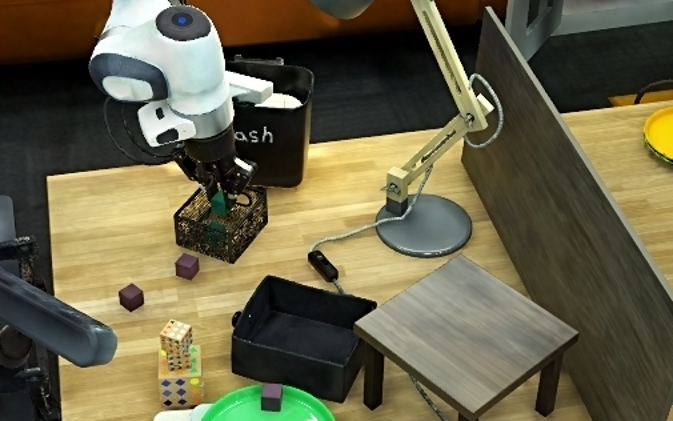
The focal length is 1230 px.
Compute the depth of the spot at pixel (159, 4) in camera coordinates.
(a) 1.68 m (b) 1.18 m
(a) 1.68 m

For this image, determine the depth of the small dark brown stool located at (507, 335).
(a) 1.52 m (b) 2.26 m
(a) 1.52 m

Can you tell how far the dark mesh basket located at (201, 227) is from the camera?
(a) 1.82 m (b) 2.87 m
(a) 1.82 m

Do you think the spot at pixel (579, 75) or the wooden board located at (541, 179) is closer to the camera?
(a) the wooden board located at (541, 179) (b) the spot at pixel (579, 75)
(a) the wooden board located at (541, 179)

